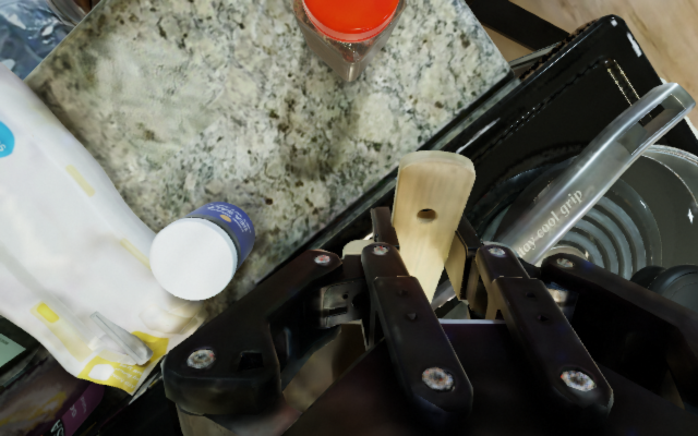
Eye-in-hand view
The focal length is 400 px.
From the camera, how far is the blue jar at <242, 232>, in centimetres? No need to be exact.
About 35 centimeters
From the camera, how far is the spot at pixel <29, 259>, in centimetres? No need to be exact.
About 33 centimeters
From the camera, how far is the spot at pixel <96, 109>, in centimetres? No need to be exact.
About 36 centimeters
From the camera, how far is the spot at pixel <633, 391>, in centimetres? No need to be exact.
About 8 centimeters
